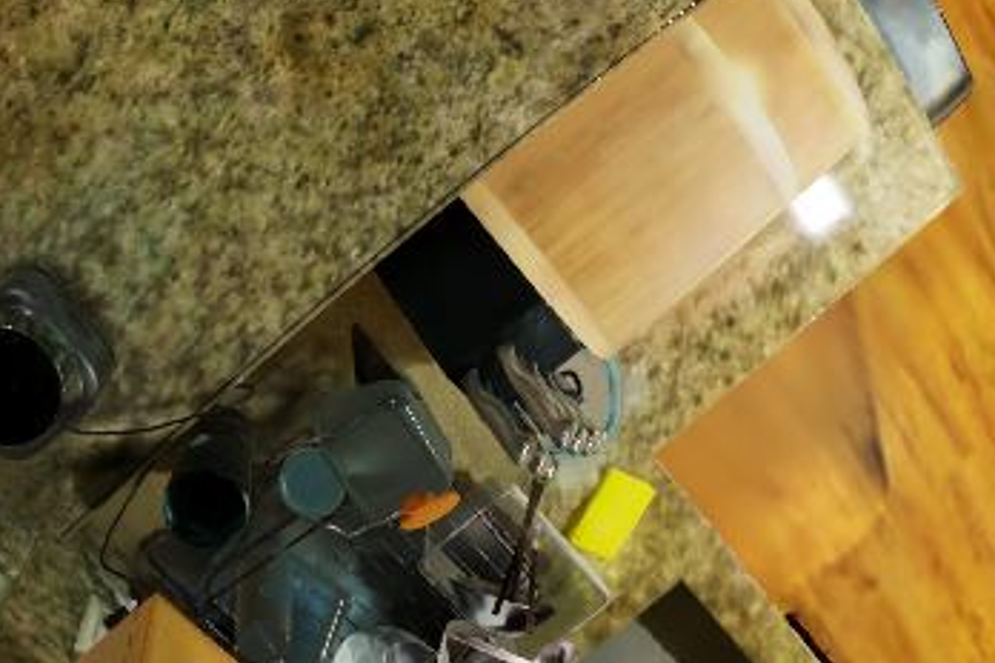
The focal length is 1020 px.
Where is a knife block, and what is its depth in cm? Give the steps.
Pixel: (450, 290)
Endpoints: (453, 382), (551, 306)
Apparent span = √((551 - 453)² + (382 - 306)²) = 124 px
Real span ≈ 12.6 cm
Distance from the camera = focal length × real span / apparent span = 1020 × 12.6 / 124 = 103.6 cm
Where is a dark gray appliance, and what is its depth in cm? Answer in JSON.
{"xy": [15, 390], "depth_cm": 92.4}
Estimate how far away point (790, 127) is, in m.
1.215
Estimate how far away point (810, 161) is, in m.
1.236
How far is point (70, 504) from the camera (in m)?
1.084
